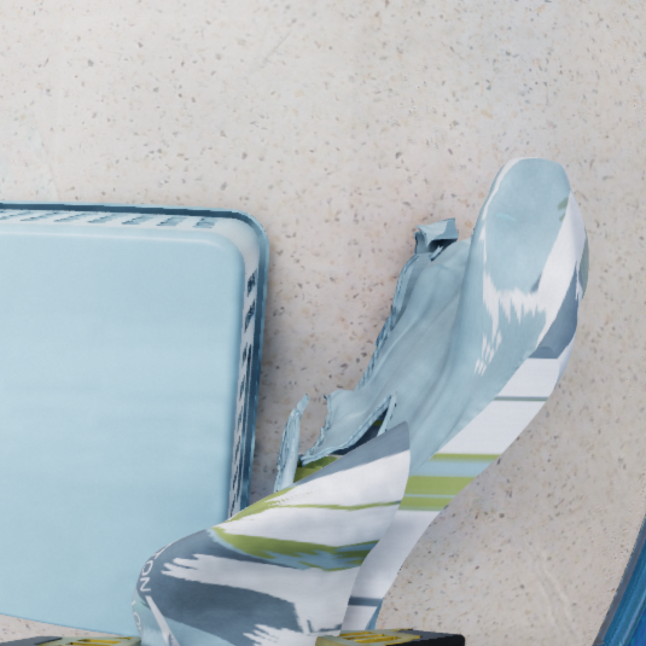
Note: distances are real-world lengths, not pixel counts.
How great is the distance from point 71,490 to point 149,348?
73mm

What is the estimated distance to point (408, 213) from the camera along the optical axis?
11.73 inches

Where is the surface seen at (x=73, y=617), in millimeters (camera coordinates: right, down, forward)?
(-113, 142, 233)

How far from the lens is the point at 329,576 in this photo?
0.123 meters

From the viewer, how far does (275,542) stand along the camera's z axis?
10.4cm

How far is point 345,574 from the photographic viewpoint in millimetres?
125

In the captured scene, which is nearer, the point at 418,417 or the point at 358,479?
the point at 358,479

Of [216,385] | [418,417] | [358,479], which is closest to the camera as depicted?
[358,479]

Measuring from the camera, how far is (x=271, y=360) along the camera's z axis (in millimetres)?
304

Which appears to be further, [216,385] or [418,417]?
[216,385]

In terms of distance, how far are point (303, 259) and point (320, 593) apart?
0.194 metres

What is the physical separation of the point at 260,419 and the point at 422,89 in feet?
0.643

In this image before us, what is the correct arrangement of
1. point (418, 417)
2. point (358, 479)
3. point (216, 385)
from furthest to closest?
1. point (216, 385)
2. point (418, 417)
3. point (358, 479)

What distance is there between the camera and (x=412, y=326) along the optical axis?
0.801 ft

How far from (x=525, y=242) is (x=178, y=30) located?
210 millimetres

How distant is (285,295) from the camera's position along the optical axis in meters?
0.298

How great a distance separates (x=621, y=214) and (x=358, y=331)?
0.575 feet

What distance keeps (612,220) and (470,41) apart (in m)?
0.131

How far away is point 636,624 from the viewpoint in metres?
0.448

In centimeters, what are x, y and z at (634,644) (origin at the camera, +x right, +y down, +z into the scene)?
(31.0, 29.7, 44.3)

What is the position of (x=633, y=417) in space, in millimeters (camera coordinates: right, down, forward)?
(205, 60, 342)

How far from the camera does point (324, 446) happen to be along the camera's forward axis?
0.215 metres
